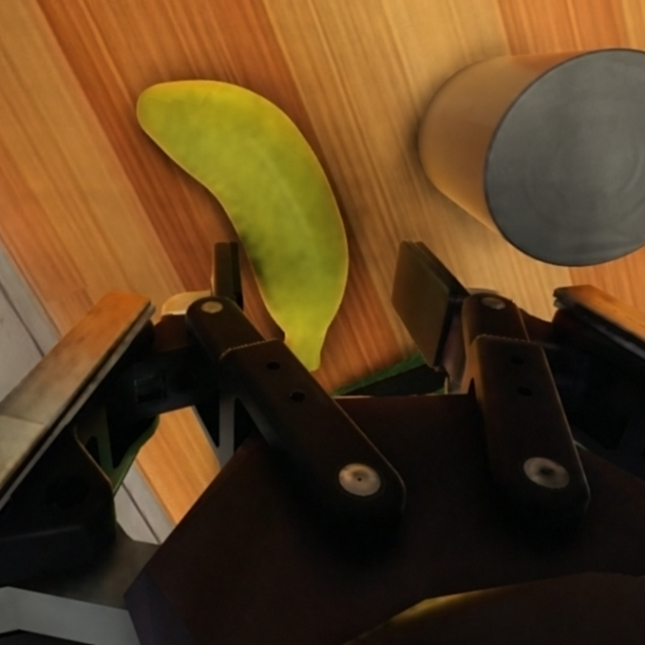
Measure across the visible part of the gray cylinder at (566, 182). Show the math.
Physical size ≈ 4.4 cm
Endpoints: (557, 52), (573, 266)
Apparent size = √((573 − 557)² + (266 − 52)²) = 215 px
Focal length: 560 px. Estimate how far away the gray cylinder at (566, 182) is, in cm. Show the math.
Distance from the camera = focal length × physical size / apparent size = 560 × 4.4 / 215 = 11.5 cm
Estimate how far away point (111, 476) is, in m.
0.107
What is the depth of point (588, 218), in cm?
11.7
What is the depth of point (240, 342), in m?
0.108
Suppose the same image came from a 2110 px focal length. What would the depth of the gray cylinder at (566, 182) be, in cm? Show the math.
Distance from the camera = focal length × physical size / apparent size = 2110 × 4.4 / 215 = 43.2 cm
